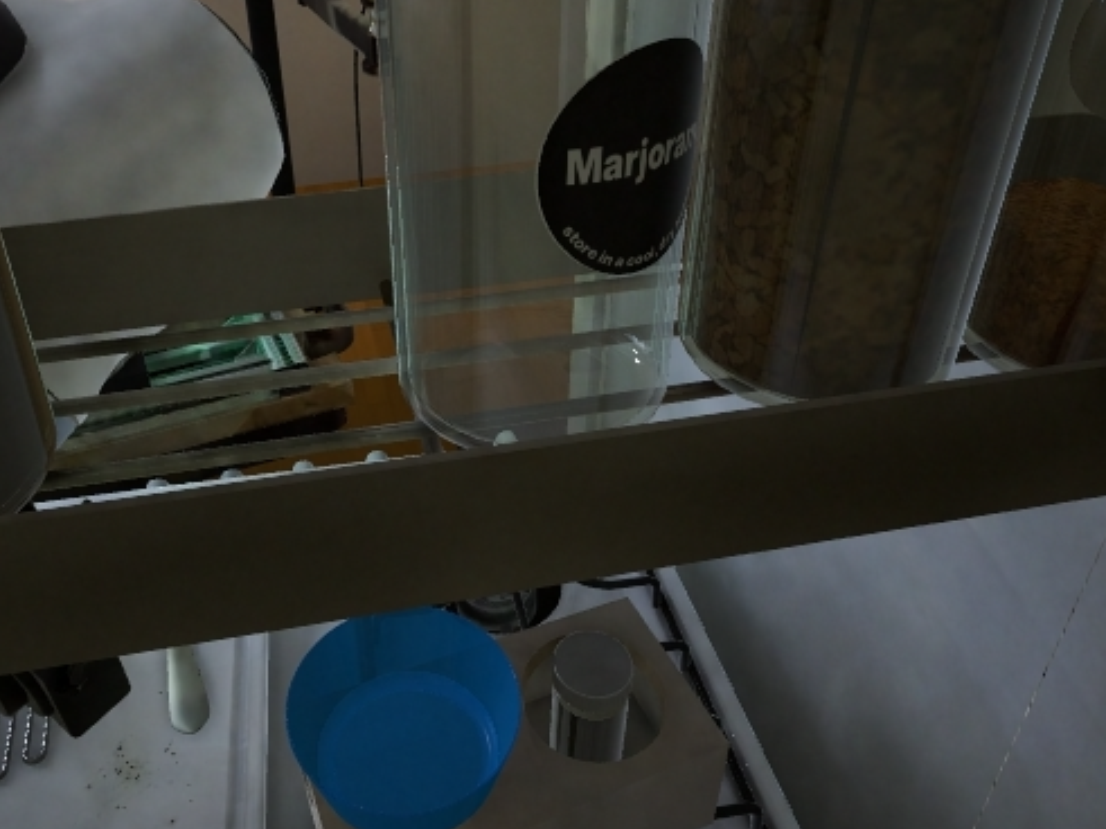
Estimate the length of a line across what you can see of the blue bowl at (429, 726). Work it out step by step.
Physical span ≈ 12.0 cm
Opposite edges: (286, 721), (519, 721)
Span in pixels = 519 - 286 = 233 px
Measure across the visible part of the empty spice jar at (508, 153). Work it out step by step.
Physical span ≈ 3.9 cm
Opposite edges: (385, 157), (695, 147)
Span in pixels = sqrt((695 - 385)^2 + (157 - 147)^2) = 310 px
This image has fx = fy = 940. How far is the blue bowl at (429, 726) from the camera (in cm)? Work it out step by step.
Distance = focal length * physical span / span in pixels = 940 * 12.0 / 233 = 48.4 cm
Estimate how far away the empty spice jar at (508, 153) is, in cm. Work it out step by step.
Distance = focal length * physical span / span in pixels = 940 * 3.9 / 310 = 11.8 cm
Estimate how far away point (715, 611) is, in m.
0.79
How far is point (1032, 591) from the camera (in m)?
0.42
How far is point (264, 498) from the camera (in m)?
0.11
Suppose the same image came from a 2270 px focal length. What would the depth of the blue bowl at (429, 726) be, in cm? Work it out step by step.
Distance = focal length * physical span / span in pixels = 2270 * 12.0 / 233 = 116.9 cm
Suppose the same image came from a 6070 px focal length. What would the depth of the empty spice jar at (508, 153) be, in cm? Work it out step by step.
Distance = focal length * physical span / span in pixels = 6070 * 3.9 / 310 = 76.4 cm
